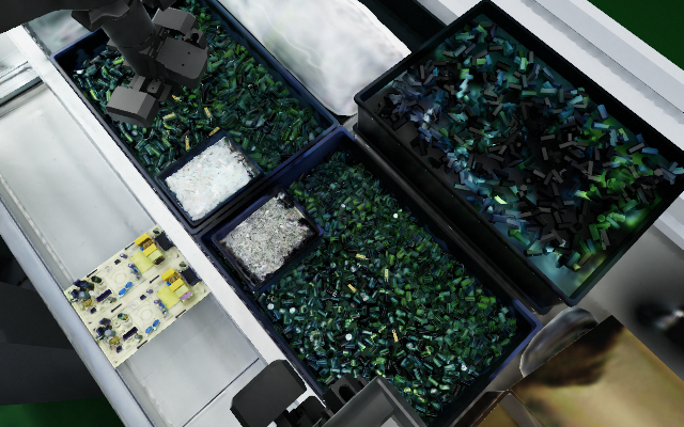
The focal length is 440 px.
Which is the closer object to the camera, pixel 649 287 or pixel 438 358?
pixel 438 358

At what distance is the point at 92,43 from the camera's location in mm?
746

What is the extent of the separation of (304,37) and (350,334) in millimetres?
448

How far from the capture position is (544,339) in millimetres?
579

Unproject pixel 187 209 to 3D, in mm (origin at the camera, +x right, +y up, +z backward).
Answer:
(-222, 5, -638)

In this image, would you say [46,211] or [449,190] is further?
[46,211]

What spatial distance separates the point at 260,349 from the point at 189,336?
0.128 metres

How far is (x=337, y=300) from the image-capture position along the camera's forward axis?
627 millimetres

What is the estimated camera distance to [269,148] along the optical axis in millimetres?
712

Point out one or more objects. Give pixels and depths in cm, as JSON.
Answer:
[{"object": "metal rail", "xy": [110, 381], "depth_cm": 54.5}, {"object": "cream circuit board", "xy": [144, 280], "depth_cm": 59.5}]

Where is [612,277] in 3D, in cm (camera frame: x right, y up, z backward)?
(41.5, -9.7, -68.1)

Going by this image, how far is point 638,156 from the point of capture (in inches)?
23.58

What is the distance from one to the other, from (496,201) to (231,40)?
1.763 ft

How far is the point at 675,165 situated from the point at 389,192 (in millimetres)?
380

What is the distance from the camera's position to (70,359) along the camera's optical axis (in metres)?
0.817

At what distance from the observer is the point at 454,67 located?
2.081ft

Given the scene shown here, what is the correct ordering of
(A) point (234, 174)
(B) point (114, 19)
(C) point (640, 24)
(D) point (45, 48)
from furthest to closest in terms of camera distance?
(C) point (640, 24) → (D) point (45, 48) → (A) point (234, 174) → (B) point (114, 19)

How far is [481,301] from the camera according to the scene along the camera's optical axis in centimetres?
62.0
